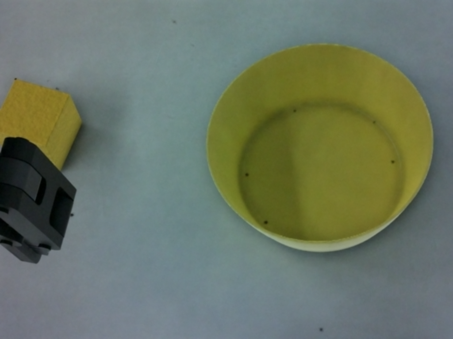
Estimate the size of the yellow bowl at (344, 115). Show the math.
Actual size ~ 11.5 cm
Edges: (250, 224), (389, 62)
Size in pixels = sqrt((389 - 250)**2 + (224 - 62)**2) = 213 px
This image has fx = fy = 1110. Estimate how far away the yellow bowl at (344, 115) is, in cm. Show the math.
Depth = focal length * actual size / size in pixels = 1110 * 11.5 / 213 = 59.9 cm
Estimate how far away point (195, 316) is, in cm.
59.7
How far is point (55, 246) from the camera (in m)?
0.421
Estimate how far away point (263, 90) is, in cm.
62.2
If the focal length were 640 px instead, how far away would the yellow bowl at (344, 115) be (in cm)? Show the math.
Depth = focal length * actual size / size in pixels = 640 * 11.5 / 213 = 34.6 cm
